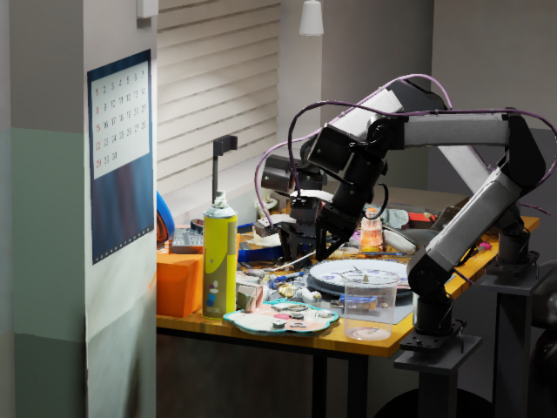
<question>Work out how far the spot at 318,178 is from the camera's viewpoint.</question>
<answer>That's 353 cm.</answer>
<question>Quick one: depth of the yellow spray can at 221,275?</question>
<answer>The depth is 319 cm.</answer>
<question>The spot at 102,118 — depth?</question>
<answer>Somewhere near 293 cm.</answer>
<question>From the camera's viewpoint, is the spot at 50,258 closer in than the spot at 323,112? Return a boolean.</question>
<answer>True</answer>
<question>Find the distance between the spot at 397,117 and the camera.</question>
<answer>288 cm.</answer>
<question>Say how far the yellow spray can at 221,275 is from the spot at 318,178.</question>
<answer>I'd say 43 cm.</answer>
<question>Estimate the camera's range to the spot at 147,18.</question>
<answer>Depth: 306 cm.</answer>
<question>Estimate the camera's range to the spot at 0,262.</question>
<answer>I'd estimate 294 cm.</answer>
